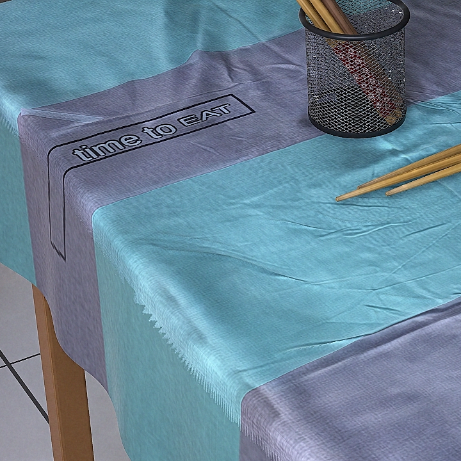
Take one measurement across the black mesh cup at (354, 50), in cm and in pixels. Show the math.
Actual size ≈ 12.1 cm
Opposite edges: (354, 2), (354, 138)
Apparent size = 138 - 2 = 136 px
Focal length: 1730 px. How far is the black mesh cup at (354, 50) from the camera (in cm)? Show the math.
Depth = focal length × actual size / apparent size = 1730 × 12.1 / 136 = 153.9 cm
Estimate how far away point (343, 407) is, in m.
1.153
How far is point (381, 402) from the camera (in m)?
1.158
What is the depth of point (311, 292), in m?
1.267
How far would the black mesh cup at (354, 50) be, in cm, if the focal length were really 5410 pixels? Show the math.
Depth = focal length × actual size / apparent size = 5410 × 12.1 / 136 = 481.3 cm
